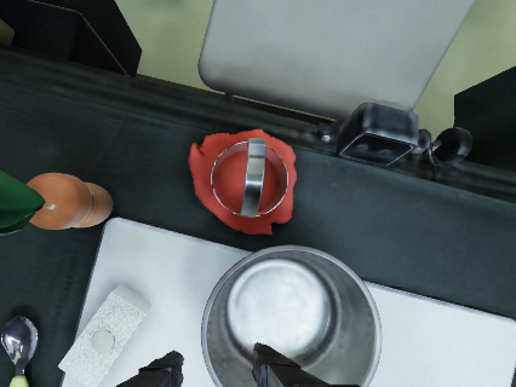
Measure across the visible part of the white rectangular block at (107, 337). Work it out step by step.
True size: about 3.3 cm
Edge pixels: (88, 324), (123, 348)
Size in pixels = sqrt((123 - 88)^2 + (348 - 324)^2) = 42 px
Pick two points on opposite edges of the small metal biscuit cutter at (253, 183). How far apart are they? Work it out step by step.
True size: about 5.8 cm
Edge pixels: (223, 151), (276, 207)
Size in pixels = sqrt((276 - 223)^2 + (207 - 151)^2) = 77 px
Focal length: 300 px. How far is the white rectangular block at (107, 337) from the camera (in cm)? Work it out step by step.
Depth = focal length * true size / size in pixels = 300 * 3.3 / 42 = 23.6 cm
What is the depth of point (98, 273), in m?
0.26
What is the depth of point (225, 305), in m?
0.25
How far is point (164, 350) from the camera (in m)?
0.25
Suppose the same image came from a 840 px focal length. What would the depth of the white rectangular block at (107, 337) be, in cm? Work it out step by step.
Depth = focal length * true size / size in pixels = 840 * 3.3 / 42 = 66.0 cm
